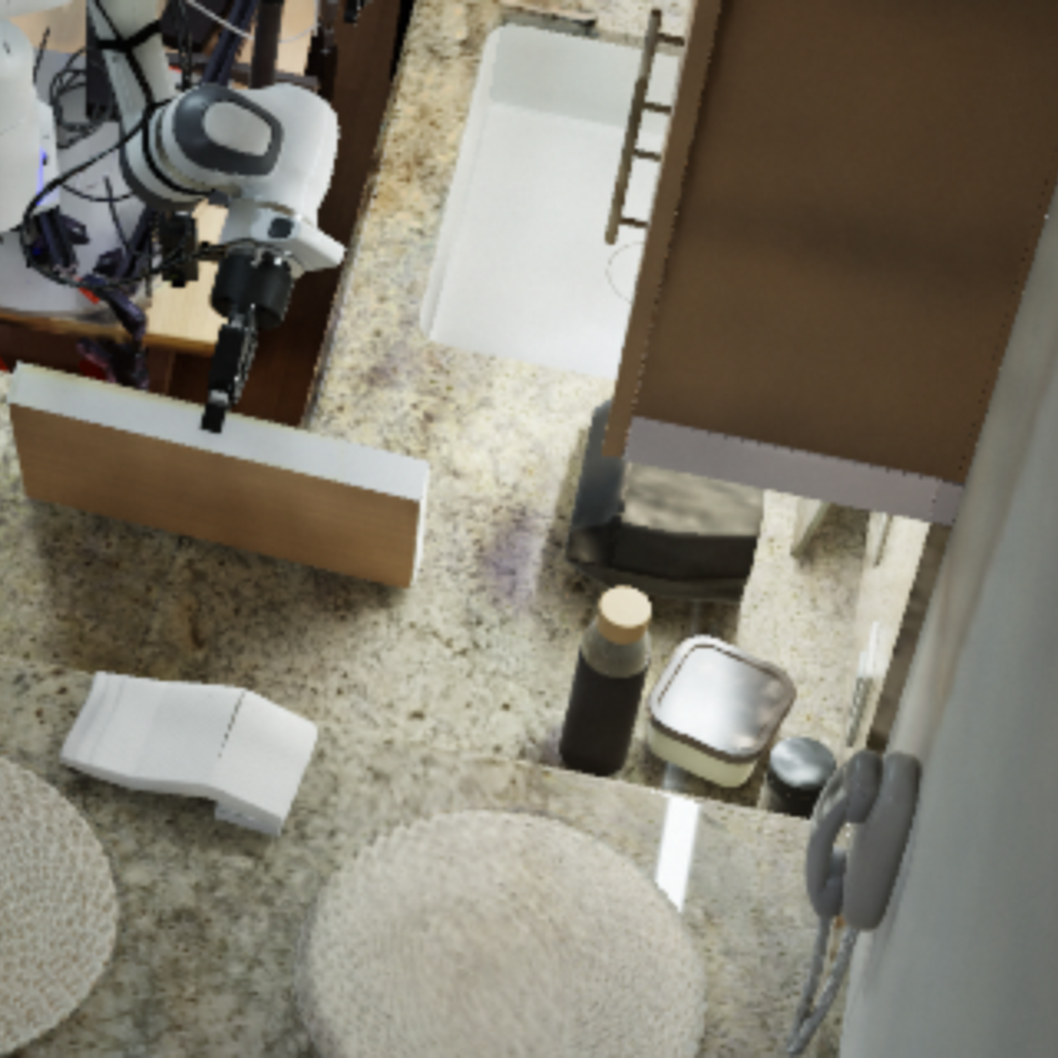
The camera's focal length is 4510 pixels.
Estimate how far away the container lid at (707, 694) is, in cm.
454.5
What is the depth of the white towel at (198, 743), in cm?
441.1
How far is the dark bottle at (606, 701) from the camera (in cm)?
444.6
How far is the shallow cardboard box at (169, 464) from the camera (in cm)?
442.5
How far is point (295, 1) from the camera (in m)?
5.348
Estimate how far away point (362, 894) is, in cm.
424.8
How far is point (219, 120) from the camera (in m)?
4.356
